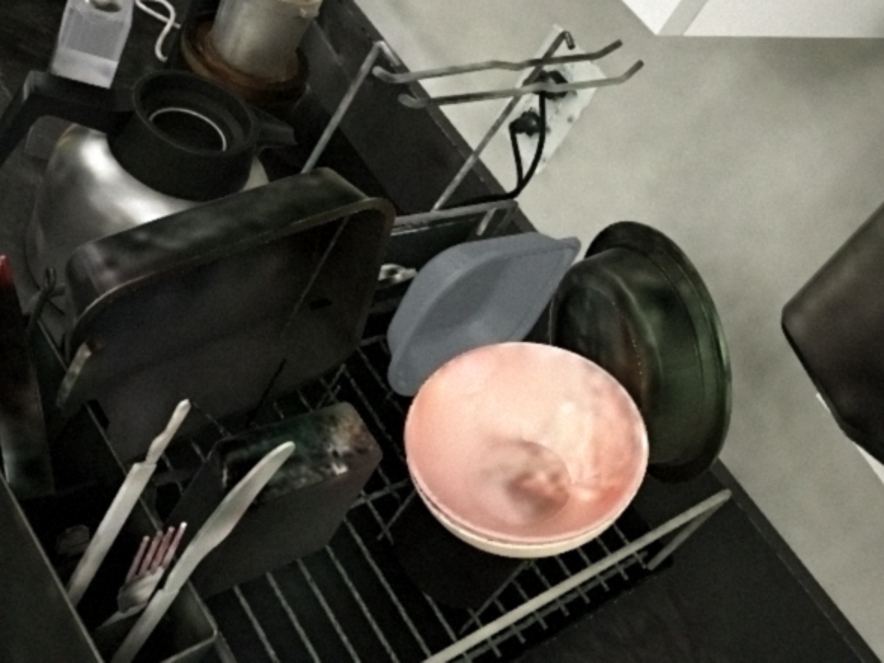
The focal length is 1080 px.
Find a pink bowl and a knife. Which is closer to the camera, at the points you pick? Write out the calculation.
Pink bowl: pixel (541, 406), depth ~ 72.6 cm
Knife: pixel (8, 314), depth ~ 47.9 cm
Compare the depths: 47.9 < 72.6
Answer: knife
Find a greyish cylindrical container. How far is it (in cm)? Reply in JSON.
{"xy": [274, 30], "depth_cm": 86.8}
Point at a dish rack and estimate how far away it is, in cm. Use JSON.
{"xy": [417, 250], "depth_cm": 83.2}
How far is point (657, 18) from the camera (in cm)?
48.2
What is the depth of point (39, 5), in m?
1.023
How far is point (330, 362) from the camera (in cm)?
74.3
